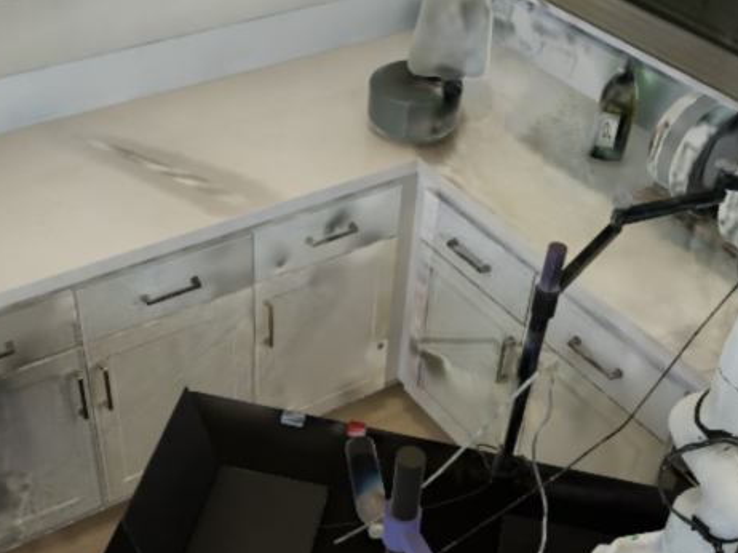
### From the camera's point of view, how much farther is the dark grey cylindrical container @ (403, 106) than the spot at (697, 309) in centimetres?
by 39 centimeters

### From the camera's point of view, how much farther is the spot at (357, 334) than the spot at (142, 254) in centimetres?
by 64 centimeters

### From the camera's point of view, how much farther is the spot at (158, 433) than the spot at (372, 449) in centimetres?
by 70 centimeters

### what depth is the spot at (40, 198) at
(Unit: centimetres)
It's 243 centimeters away.

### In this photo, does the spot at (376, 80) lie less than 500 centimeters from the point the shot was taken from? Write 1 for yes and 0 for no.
1

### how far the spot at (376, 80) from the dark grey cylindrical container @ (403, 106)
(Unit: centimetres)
The distance is about 12 centimeters.

